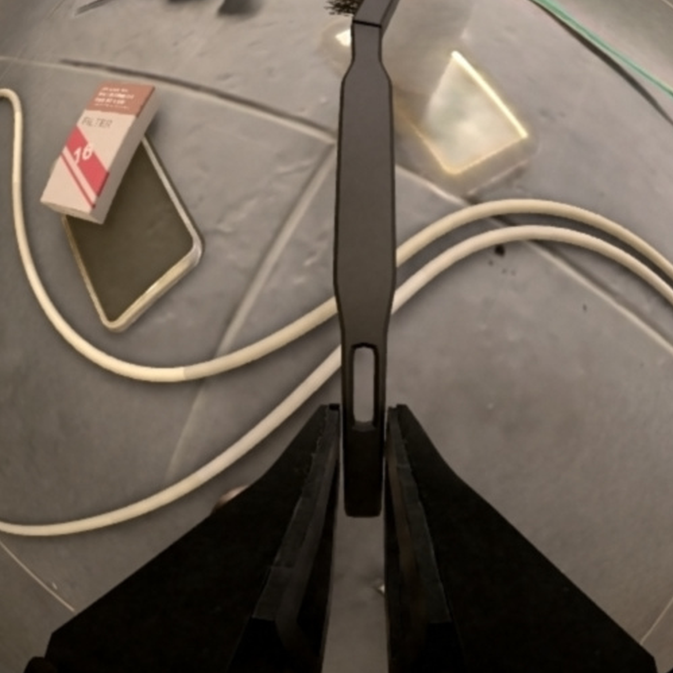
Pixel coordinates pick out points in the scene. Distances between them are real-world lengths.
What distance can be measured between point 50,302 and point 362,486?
0.268 m

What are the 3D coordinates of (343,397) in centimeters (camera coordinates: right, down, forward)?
(0.2, 1.5, 9.5)

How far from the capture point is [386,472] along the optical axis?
8.7 cm

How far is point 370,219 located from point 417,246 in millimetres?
125

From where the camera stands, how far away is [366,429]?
0.309 ft

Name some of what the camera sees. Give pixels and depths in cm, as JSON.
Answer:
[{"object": "white power cord", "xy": [211, 368], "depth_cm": 21.7}, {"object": "dark wire brush", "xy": [355, 246], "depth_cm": 9.4}, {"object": "dark rounded rectangular slab", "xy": [144, 263], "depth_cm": 23.0}]

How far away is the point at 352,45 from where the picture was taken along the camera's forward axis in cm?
9.5

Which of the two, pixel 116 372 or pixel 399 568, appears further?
pixel 116 372

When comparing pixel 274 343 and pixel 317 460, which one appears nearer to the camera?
pixel 317 460

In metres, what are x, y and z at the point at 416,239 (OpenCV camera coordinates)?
(0.045, -0.056, 0.211)

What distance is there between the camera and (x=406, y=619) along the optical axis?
0.065 metres

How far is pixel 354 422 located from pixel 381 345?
0.068 ft

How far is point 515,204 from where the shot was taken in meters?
0.207

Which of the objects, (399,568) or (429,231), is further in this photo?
(429,231)

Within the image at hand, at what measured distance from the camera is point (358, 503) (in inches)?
3.70

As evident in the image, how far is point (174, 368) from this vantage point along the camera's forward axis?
220mm

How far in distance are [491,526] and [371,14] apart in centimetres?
13.9

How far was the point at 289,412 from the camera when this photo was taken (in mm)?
214
